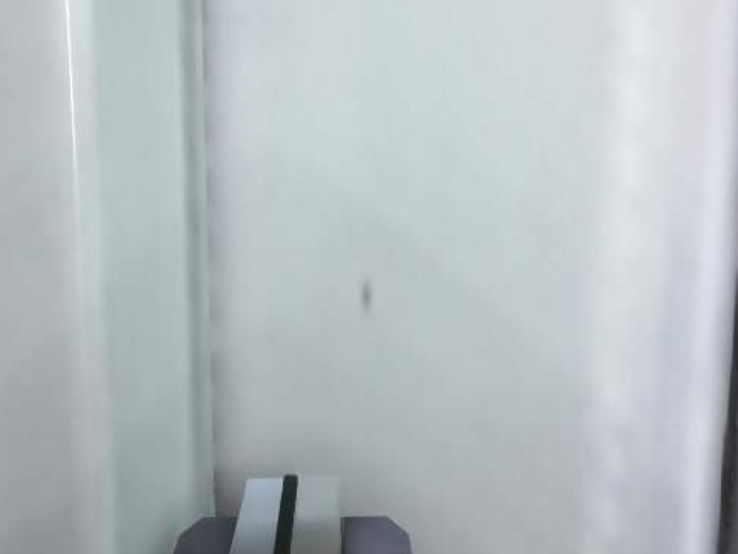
(1) Let me know the depth of the surface at (26, 425). Give it in m. Tell me briefly.
Solution: I'd say 0.170 m.
(2) how far away is the surface at (3, 105) from the camera in this shot
Give it in m. Tell me briefly.
Solution: I'd say 0.160 m.
(3) How far is the surface at (351, 351) from me, looking through this camera? Give it in m. Tell me briefly.
Solution: About 0.182 m from the camera.
(4) distance the surface at (555, 347) and the surface at (3, 105)
Give it in m. Tell me briefly.
Solution: Approximately 0.071 m.
(5) Need depth of the surface at (612, 345) from the camera. Give it in m. Tell me briefly.
Solution: 0.168 m.
(6) Camera-to-surface at (16, 323) range? Give it in m. Tell me briefly.
Solution: 0.167 m from the camera.
(7) Straight-line distance, the surface at (16, 323) to the surface at (612, 345)? Give it in m. Tell me briefly.
Solution: About 0.071 m, straight-line.
